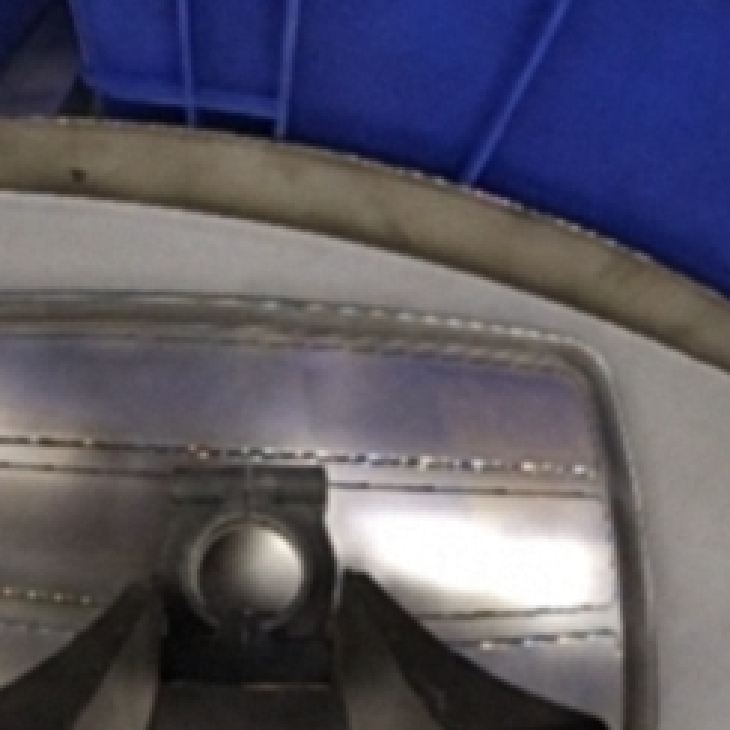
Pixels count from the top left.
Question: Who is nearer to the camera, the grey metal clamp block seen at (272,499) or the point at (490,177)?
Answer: grey metal clamp block seen at (272,499)

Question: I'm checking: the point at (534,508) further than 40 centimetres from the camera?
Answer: Nope

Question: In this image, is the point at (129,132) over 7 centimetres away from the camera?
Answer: Yep

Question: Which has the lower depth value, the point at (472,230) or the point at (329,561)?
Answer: point at (329,561)

